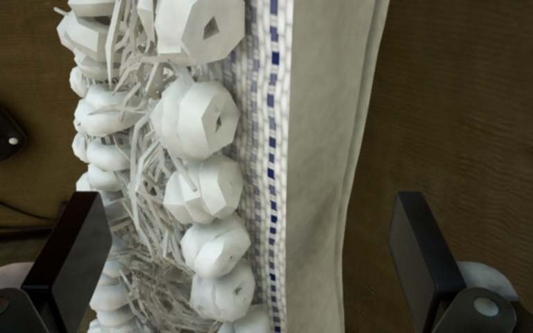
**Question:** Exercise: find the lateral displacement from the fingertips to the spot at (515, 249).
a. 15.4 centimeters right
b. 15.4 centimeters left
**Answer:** a

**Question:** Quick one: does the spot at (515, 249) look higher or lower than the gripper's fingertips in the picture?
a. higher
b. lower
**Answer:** b

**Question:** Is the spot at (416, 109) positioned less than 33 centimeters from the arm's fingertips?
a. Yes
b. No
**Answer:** a

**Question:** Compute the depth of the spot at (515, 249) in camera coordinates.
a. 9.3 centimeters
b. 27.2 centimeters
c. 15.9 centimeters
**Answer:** b

